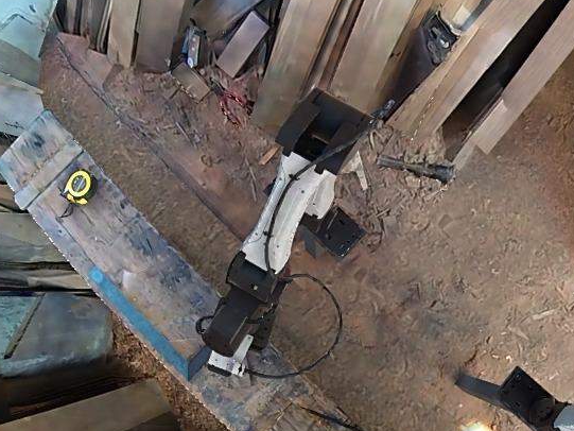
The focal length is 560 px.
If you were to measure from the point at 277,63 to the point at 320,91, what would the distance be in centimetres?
88.3

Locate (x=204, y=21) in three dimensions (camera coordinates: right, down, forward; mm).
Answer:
(-280, -625, 1751)

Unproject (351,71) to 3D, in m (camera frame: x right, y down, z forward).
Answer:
(0.177, -0.401, 1.526)

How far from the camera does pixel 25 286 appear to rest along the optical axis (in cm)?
134.8

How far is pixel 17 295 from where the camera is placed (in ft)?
4.110

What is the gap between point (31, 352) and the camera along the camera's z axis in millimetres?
1267

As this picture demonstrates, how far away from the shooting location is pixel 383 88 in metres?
1.602

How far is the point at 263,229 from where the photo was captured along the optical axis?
766 millimetres

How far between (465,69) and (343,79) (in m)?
0.354

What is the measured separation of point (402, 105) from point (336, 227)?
2.445 ft

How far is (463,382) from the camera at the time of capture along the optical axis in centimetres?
157.3

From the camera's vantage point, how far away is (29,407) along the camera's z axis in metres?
1.161

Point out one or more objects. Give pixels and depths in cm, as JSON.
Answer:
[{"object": "light brown plank", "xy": [382, 30], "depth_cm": 139.2}, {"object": "blue grey leaning slab", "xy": [61, 315], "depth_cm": 139.5}, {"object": "short grey board", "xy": [222, 3], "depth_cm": 169.1}]

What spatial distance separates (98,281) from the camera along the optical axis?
1.116 meters
